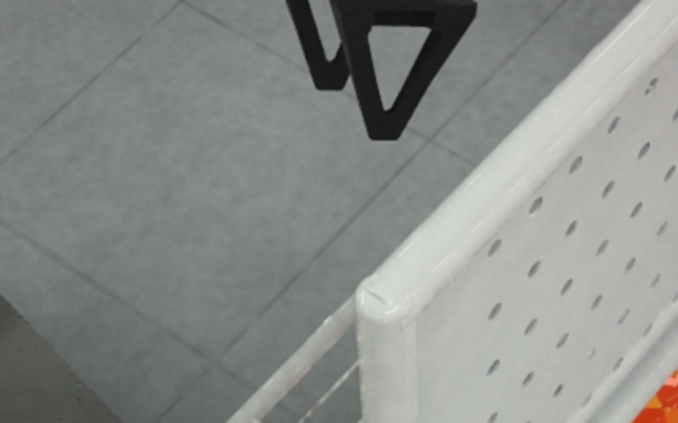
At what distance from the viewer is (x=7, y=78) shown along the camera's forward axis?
7.903 feet

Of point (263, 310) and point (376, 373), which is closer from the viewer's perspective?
point (376, 373)

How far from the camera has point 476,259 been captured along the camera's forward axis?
461 millimetres

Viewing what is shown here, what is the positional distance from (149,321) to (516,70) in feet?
1.823

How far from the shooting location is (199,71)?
2399 mm

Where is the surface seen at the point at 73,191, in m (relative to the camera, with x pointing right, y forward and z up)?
(-0.312, 2.292, 0.023)

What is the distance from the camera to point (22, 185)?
2.302 metres

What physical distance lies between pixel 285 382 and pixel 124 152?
1.314 metres

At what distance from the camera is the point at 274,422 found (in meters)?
2.084

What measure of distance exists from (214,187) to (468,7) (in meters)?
1.393

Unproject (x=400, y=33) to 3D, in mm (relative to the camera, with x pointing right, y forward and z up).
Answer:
(76, 2421, 220)

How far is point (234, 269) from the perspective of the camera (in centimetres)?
221.1

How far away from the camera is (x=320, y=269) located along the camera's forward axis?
220.5 cm

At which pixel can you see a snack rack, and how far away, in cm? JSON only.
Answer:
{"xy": [411, 357], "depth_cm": 43.5}

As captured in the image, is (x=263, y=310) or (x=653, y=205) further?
(x=263, y=310)

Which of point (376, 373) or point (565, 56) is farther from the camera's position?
point (565, 56)

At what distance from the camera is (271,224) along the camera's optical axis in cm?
224.8

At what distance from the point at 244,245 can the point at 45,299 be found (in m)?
0.233
